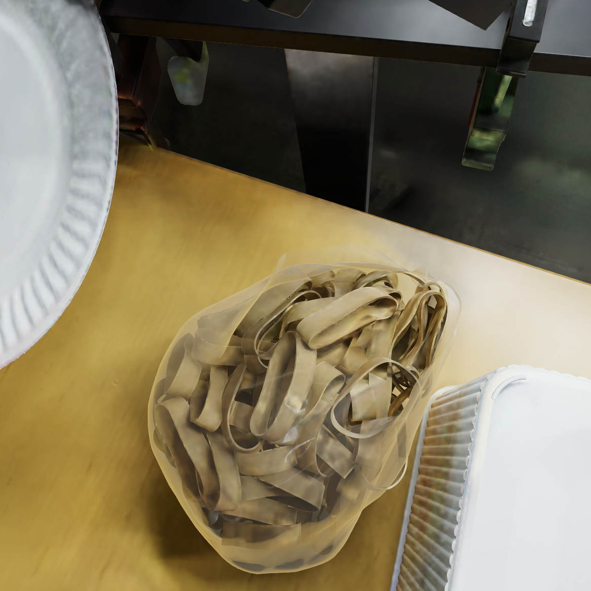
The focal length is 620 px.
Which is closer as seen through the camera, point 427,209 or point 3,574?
point 3,574

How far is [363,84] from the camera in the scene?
0.556m

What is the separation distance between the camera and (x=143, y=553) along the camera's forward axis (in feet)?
1.434

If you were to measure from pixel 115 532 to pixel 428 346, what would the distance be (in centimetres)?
26.3

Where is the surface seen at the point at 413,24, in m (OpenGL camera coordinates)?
(0.072, 0.166, -0.377)

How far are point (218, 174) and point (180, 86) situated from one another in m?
0.107

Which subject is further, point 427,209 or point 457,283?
point 427,209

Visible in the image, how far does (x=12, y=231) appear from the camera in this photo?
28.7cm

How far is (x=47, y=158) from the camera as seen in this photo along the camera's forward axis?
0.278m

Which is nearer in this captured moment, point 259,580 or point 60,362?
point 259,580

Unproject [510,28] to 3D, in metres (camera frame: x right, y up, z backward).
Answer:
(0.111, 0.138, -0.319)

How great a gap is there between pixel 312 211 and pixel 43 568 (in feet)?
1.067

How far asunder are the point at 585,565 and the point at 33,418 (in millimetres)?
380

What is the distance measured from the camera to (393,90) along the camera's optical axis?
134.7cm

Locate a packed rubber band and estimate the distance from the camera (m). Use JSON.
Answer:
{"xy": [332, 329], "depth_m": 0.325}

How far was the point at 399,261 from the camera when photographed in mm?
478

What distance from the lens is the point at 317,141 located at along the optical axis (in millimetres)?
666

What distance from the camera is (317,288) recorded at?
359 mm
